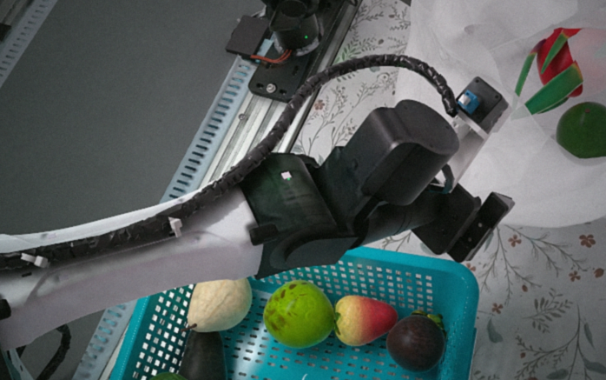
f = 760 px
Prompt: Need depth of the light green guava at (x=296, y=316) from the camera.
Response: about 81.3 cm

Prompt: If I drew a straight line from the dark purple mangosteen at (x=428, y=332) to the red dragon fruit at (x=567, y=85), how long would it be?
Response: about 32.3 cm

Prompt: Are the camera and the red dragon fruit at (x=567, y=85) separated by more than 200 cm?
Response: no

